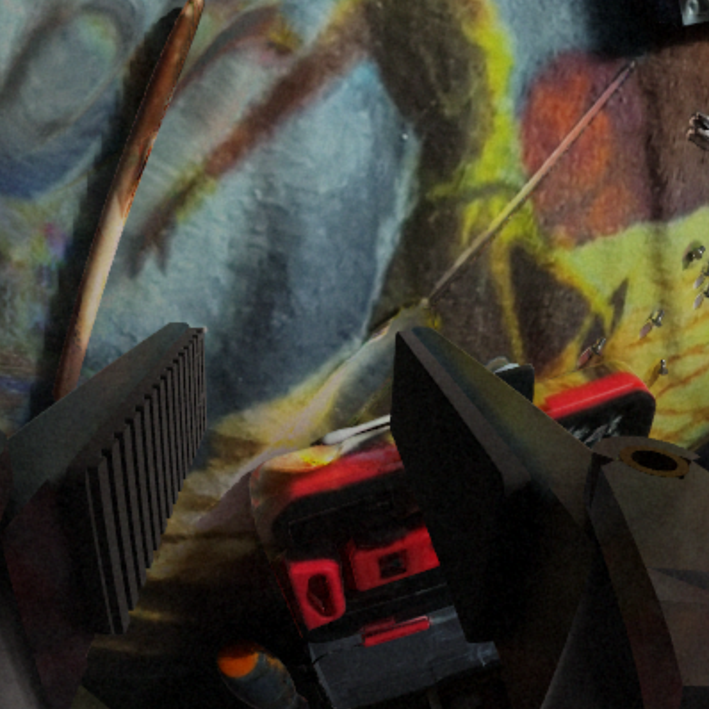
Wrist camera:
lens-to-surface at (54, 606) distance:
42 mm
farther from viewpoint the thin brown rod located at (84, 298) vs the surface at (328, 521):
the surface at (328, 521)
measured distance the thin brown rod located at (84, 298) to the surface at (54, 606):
118 mm
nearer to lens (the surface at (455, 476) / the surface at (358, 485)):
the surface at (455, 476)
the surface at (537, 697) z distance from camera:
43 mm
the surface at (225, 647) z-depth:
251 mm
